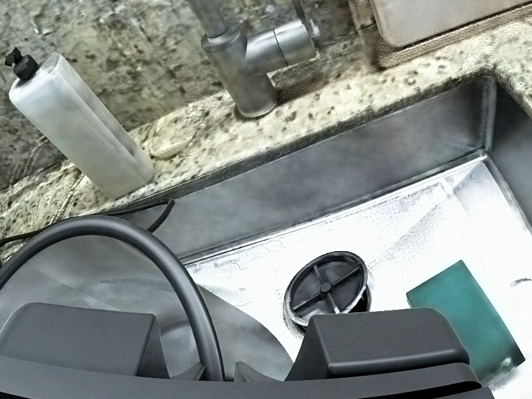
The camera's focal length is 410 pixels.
<question>Does the end effector have to travel left to line up with the faucet at (250, 68)? Return a boolean.</question>
<answer>False</answer>
<question>In the direction the gripper is pointing, how far off is the dark gray sink stopper?</question>
<answer>Around 10.3 inches</answer>
<question>if the hand moves 30 inches straight ahead, does it still fall short of the white soap bottle at (92, 152)
Return a boolean.</question>
<answer>False</answer>
<question>What's the left-right separation from the fingertips to the white soap bottle at (92, 152)?</question>
<answer>Left by 5.4 inches</answer>
<question>How far apart sideways are the gripper tips and the dark gray sink stopper, and in what direction?</question>
<answer>Right by 5.1 inches</answer>
